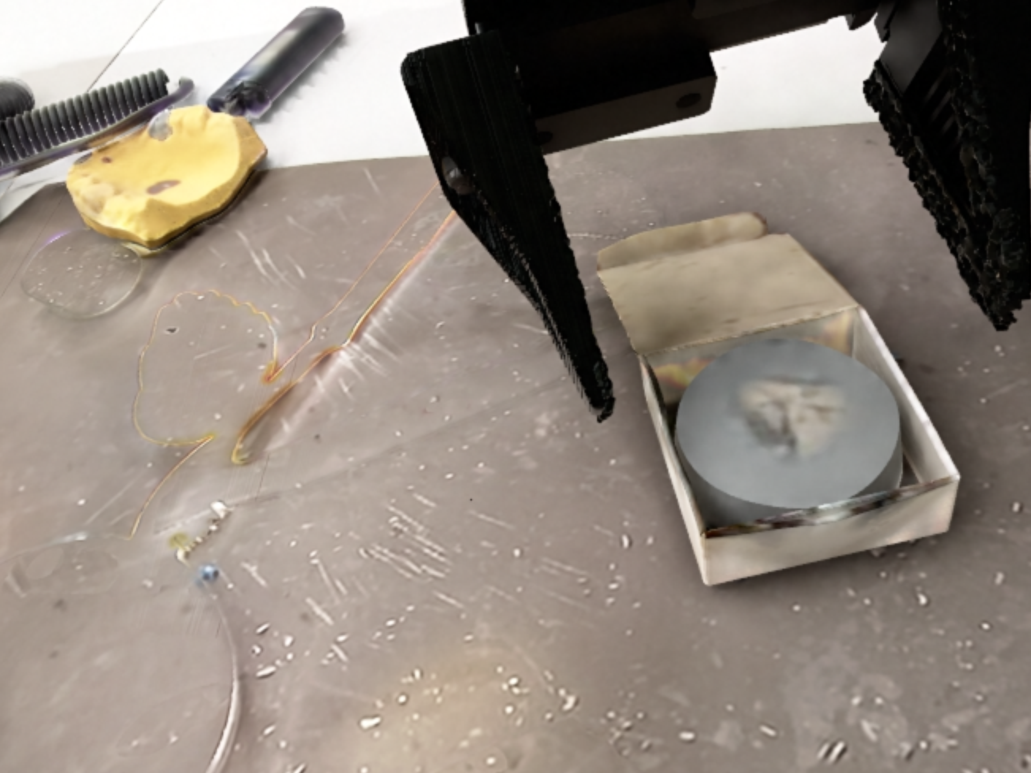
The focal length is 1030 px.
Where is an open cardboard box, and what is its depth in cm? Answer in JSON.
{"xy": [675, 298], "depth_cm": 25.9}
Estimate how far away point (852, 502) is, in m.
0.199
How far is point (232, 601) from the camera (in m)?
0.227
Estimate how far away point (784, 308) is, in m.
0.243
